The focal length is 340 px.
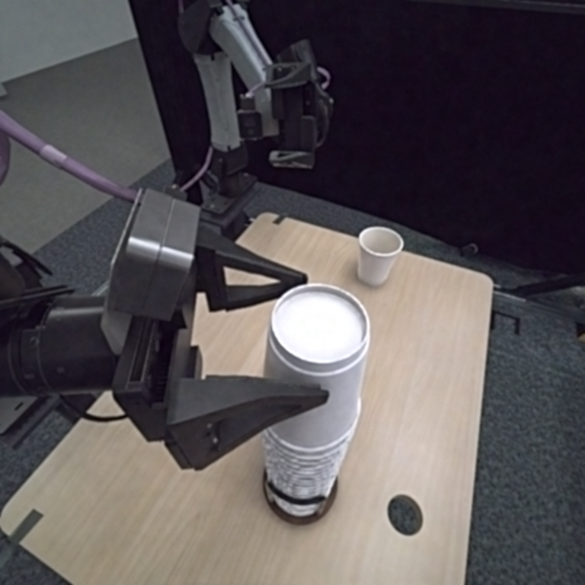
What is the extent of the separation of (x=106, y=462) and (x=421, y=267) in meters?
0.73

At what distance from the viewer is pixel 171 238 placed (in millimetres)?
128

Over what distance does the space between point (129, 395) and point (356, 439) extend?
1.543ft

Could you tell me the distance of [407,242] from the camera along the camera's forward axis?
1.96 metres

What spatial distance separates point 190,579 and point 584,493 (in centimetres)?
134.2

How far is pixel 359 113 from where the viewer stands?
1.72 m

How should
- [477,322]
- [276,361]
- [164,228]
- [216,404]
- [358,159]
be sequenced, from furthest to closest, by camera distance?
1. [358,159]
2. [477,322]
3. [276,361]
4. [216,404]
5. [164,228]

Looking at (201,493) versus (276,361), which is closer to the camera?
(276,361)

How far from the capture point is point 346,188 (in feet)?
6.79

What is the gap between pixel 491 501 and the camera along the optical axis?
1.11 meters

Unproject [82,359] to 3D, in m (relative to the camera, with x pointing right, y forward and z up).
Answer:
(-0.109, 0.175, -0.035)

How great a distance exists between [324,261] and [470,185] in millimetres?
1273

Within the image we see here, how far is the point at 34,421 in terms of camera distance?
558mm

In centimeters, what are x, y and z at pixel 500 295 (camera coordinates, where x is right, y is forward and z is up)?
(102.7, 166.8, -1.7)

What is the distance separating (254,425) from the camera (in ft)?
0.61

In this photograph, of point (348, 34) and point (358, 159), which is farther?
point (358, 159)

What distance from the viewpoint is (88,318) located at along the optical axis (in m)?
0.18
